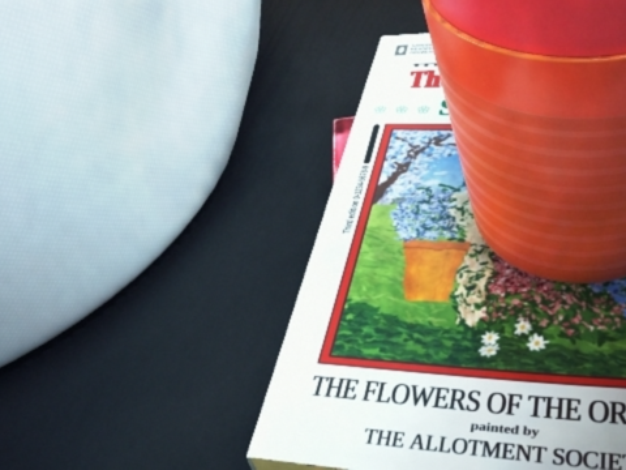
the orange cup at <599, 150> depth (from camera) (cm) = 21.2
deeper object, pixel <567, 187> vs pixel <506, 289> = pixel <506, 289>
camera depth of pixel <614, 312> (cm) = 24.7
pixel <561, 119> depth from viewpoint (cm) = 20.7
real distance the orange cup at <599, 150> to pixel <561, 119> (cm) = 1.3
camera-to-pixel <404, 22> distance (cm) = 43.9
